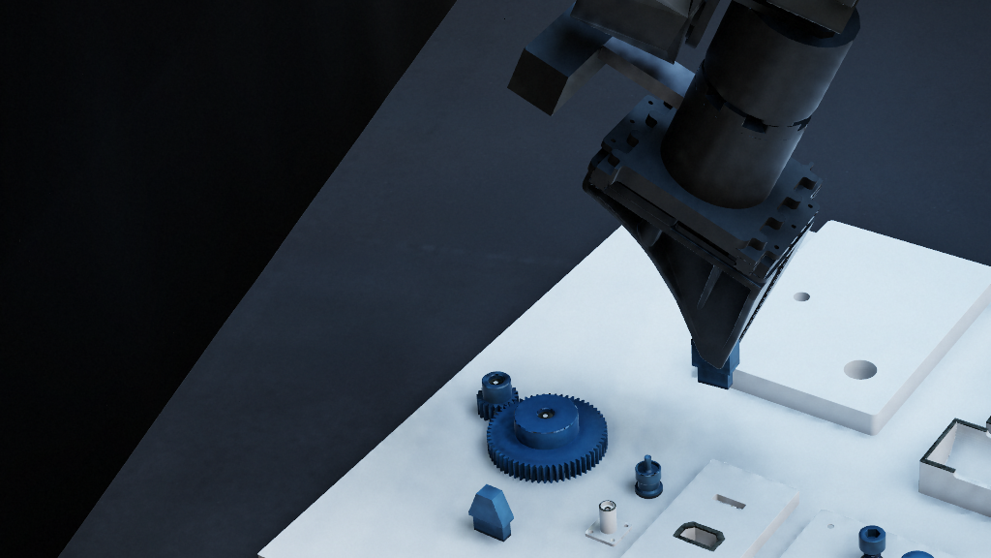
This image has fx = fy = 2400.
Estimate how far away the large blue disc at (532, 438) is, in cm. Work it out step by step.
Physical span ≈ 6.1 cm
Endpoints: (487, 438), (607, 438)
Span in the image = 607 - 487 = 120 px
Distance from the camera = focal length × physical span / span in the image = 2400 × 6.1 / 120 = 122.0 cm
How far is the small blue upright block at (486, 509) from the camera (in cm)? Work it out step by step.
Physical span ≈ 2.1 cm
Endpoints: (472, 503), (512, 520)
Span in the image = √((512 - 472)² + (520 - 503)²) = 43 px
Distance from the camera = focal length × physical span / span in the image = 2400 × 2.1 / 43 = 117.2 cm
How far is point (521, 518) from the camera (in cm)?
118.9
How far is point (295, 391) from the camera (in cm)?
129.9
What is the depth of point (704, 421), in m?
1.243
